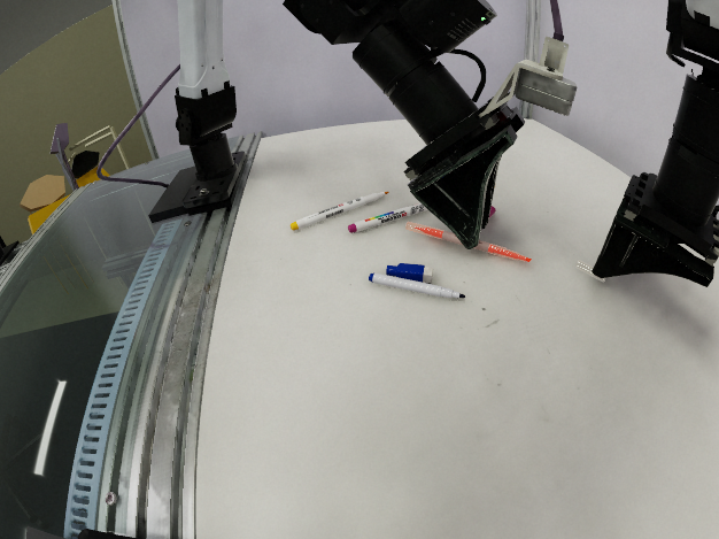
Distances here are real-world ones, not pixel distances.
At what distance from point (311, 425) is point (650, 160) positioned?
2.361ft

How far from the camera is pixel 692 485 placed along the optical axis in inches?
4.41

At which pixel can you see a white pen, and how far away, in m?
(385, 218), 0.367 m

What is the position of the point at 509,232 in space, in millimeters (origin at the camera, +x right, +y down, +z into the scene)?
(168, -43, 348)

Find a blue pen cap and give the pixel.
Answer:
[420,276]

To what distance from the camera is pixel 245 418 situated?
20.3 centimetres

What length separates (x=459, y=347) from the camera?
0.237 metres

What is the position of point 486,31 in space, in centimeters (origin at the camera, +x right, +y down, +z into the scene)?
(31.8, -61.8, 66.7)

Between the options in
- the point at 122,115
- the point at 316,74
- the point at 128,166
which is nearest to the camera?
the point at 316,74

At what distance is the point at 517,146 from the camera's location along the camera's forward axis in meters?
0.573

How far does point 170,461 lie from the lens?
181mm

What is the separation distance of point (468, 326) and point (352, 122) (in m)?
0.694

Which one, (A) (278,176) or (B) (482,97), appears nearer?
(A) (278,176)

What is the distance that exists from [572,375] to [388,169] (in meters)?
0.386

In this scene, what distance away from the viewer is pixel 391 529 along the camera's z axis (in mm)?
144

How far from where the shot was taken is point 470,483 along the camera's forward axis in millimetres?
159

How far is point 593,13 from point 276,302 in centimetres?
84.6

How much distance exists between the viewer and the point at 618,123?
50.7cm
